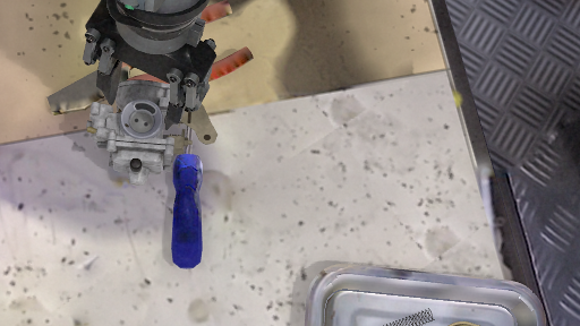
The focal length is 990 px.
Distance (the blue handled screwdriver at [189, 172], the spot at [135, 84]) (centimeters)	9.1
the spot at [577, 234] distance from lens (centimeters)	92.2
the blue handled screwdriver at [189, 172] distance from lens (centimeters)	86.0
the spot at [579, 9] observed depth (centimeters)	98.7
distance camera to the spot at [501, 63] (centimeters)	95.8
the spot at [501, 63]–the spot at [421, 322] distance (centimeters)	26.6
